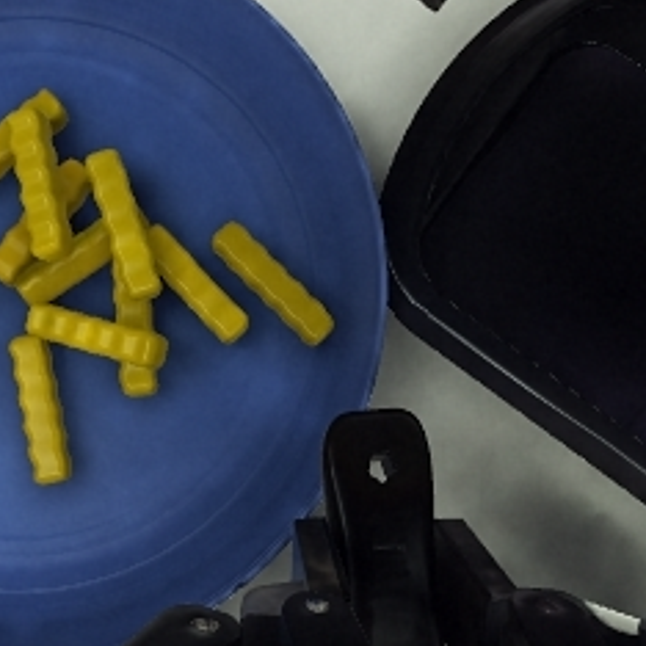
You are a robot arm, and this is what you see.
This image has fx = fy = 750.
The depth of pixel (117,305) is 0.254 m.
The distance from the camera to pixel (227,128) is 0.281 m.
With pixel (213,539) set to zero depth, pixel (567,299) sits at 0.040 m.
